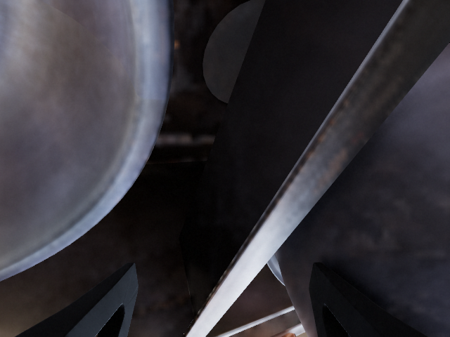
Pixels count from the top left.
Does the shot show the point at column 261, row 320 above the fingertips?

No

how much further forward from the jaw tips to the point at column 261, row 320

~3.5 inches

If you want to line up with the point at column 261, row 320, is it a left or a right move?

Right

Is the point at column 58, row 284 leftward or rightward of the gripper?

Left

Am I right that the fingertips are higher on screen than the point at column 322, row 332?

Yes

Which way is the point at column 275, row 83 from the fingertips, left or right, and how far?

0.9 inches to the right

